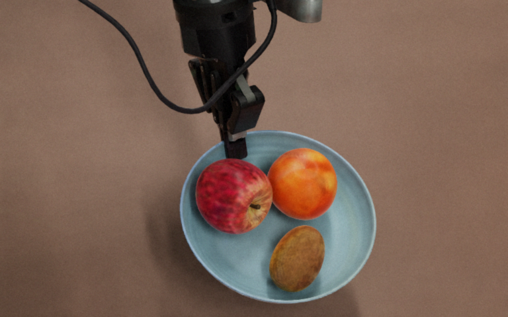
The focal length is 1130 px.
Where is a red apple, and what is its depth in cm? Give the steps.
Location: (231, 181)
Endpoints: (195, 196), (272, 196)
Span in the image = 272 - 195 = 77 px
Actual span ≈ 7.5 cm
Distance from the camera = focal length * actual span / span in the image = 1130 * 7.5 / 77 = 110.1 cm
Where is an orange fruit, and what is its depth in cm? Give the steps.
Location: (297, 185)
Endpoints: (296, 148), (310, 219)
Span in the image = sqrt((310 - 296)^2 + (219 - 148)^2) = 72 px
Actual span ≈ 7.2 cm
Distance from the camera = focal length * actual span / span in the image = 1130 * 7.2 / 72 = 113.0 cm
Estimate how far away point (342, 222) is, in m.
1.161
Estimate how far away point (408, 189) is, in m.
1.293
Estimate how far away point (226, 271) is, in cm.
110.9
